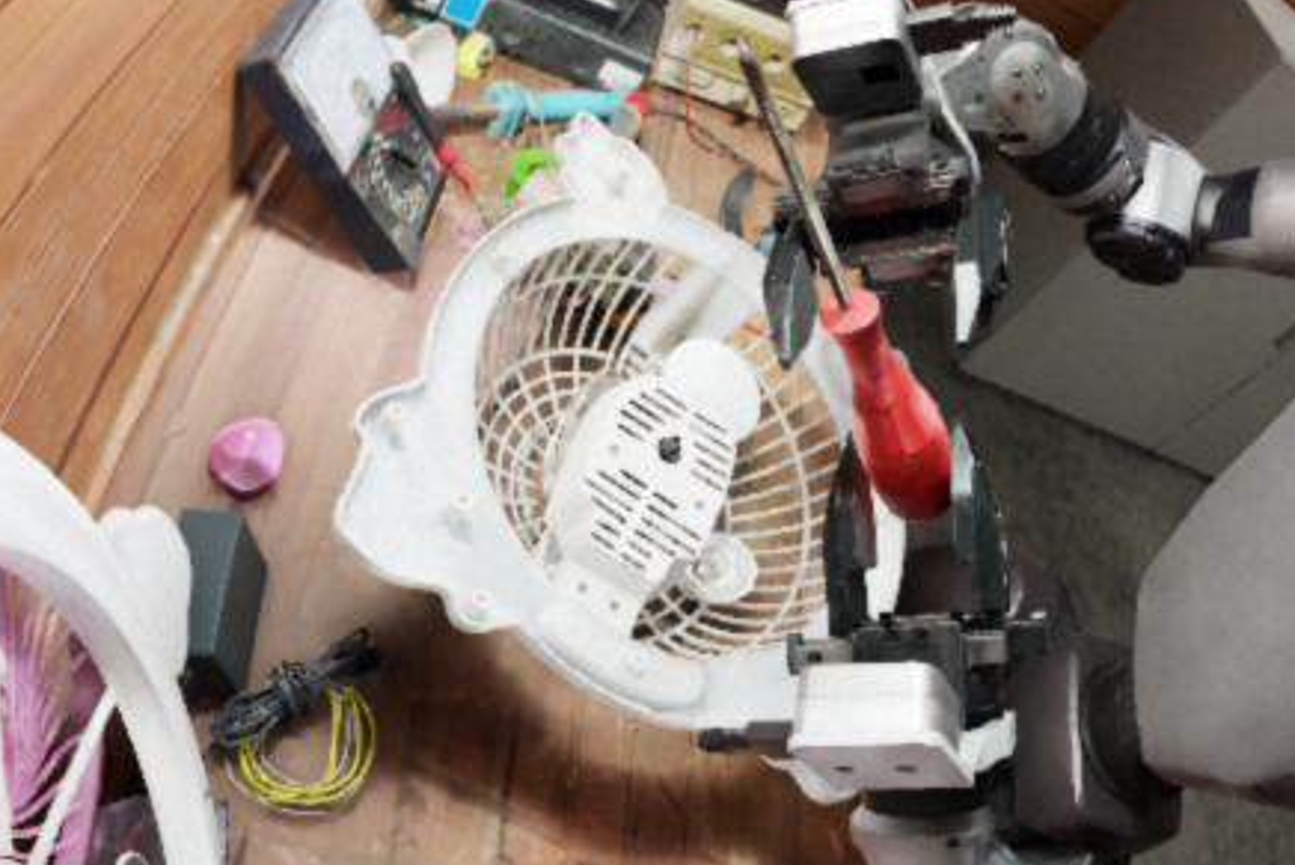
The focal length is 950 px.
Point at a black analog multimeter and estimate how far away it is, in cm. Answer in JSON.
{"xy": [337, 52], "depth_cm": 42.6}
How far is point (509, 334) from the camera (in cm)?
53.0
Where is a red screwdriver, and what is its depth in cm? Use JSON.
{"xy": [919, 453], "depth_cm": 32.6}
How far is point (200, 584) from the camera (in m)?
0.340
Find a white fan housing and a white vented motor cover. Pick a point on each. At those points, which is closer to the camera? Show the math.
White fan housing: at (411, 471), depth ≈ 33.3 cm
White vented motor cover: at (711, 405), depth ≈ 49.3 cm
Compare the depths: 33.3 < 49.3
Answer: white fan housing
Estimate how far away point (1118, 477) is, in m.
1.965
